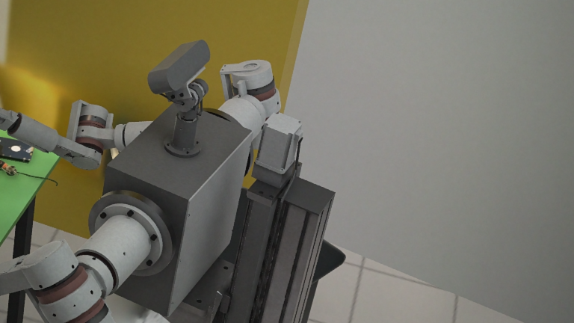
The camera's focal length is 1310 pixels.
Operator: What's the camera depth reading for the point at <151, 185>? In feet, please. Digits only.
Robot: 7.5
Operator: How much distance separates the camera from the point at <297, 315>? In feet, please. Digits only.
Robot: 8.1
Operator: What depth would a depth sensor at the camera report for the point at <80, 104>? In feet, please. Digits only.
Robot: 9.4
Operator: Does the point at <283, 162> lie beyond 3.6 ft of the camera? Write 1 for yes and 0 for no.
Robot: 1
